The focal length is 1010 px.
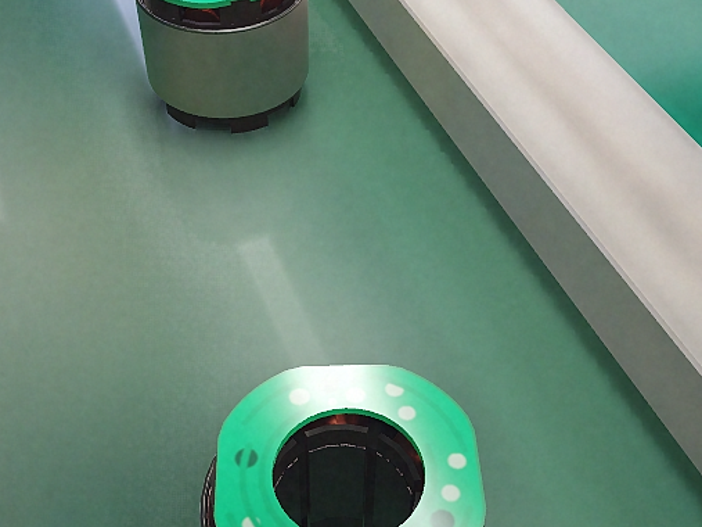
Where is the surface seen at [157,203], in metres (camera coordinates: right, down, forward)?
(-0.049, -0.015, 0.256)

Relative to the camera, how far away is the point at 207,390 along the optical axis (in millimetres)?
217

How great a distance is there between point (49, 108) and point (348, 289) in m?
0.107

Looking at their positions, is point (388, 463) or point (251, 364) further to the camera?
point (251, 364)

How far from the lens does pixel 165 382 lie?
0.218 metres

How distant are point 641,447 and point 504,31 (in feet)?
0.391

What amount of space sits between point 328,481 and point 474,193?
0.349 feet

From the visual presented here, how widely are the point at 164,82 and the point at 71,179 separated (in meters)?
0.035

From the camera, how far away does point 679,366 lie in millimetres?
201

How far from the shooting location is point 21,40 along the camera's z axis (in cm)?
30.3

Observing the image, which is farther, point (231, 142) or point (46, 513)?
point (231, 142)

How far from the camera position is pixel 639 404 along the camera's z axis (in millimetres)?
216

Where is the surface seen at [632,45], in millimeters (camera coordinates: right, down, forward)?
(75, -58, 271)

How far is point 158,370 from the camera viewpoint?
0.721ft

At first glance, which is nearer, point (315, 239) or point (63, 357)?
point (63, 357)

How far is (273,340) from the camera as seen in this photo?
0.742ft

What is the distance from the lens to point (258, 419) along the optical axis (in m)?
0.159
